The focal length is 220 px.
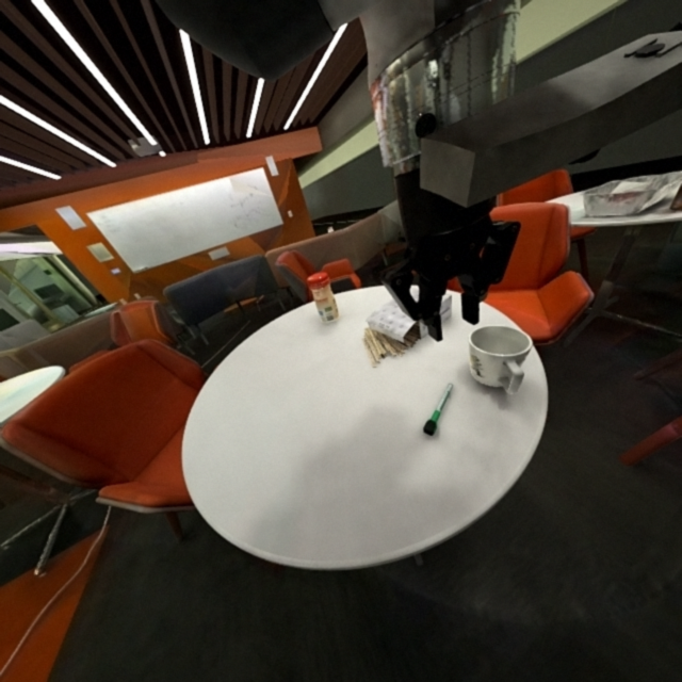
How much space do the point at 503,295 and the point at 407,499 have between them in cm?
124.6

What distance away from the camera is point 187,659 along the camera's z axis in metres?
0.725

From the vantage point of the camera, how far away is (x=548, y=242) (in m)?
1.047

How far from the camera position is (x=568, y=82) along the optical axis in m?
0.101

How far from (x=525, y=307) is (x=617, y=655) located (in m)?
1.077

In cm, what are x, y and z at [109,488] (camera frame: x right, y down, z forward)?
(-68.5, 43.6, 63.7)

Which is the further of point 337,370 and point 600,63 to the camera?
point 337,370

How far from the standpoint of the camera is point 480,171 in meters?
0.090

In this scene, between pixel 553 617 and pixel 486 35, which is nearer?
pixel 486 35

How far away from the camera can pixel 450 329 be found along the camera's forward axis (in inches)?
23.25

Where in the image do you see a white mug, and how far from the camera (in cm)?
(499, 369), 38.1 cm

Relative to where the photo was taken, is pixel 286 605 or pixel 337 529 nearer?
pixel 337 529

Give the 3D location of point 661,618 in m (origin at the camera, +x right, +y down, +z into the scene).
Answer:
(0.848, 0.735, 0.570)

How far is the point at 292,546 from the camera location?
0.301 metres

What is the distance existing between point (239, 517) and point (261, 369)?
15.38 inches

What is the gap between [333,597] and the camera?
752 mm

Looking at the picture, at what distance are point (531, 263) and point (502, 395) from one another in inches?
43.82

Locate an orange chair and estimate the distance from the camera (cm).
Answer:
[88,417], 78.8 cm

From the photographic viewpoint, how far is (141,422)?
2.949 ft

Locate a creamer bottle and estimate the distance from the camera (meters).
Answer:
[330,307], 0.769 meters
